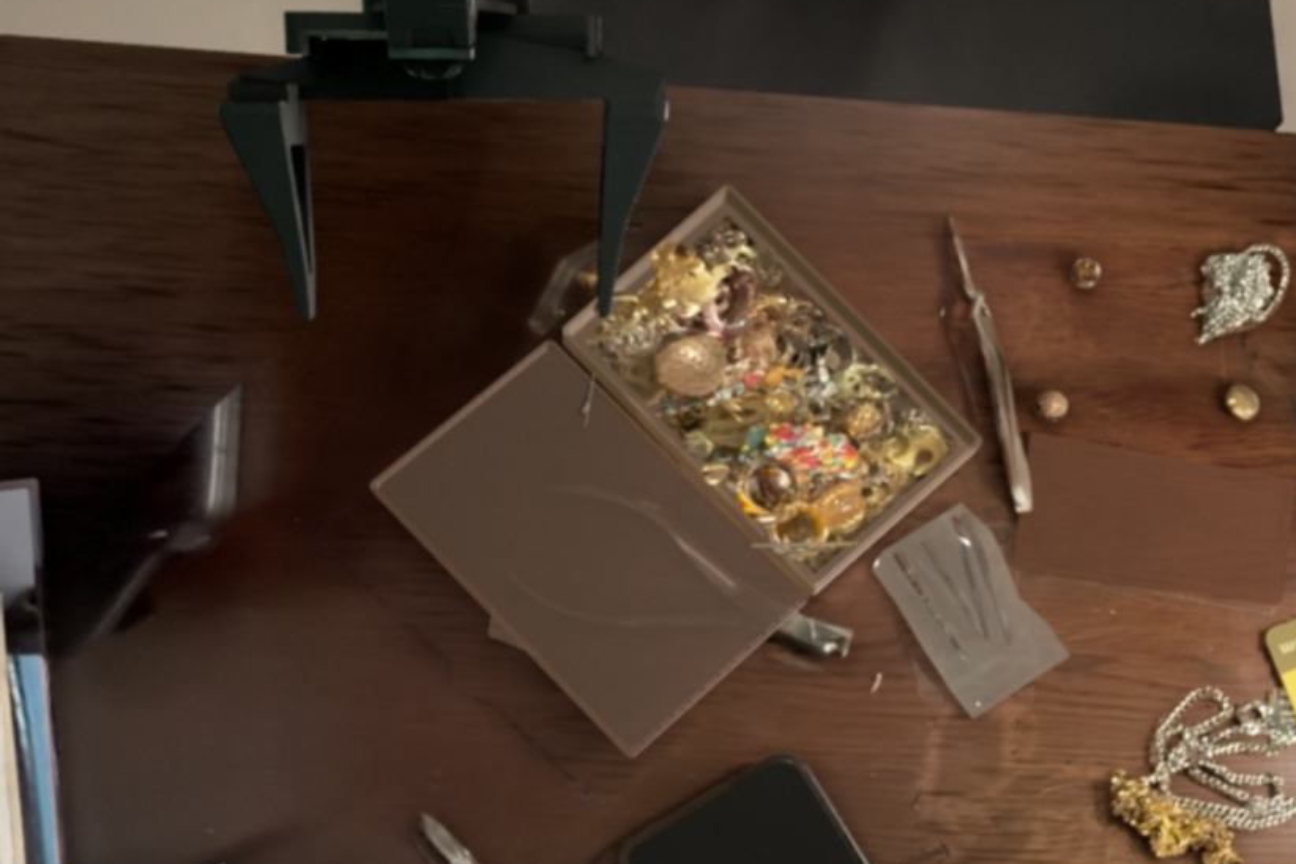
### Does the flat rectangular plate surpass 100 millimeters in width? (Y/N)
N

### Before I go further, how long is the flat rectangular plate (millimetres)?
105 millimeters

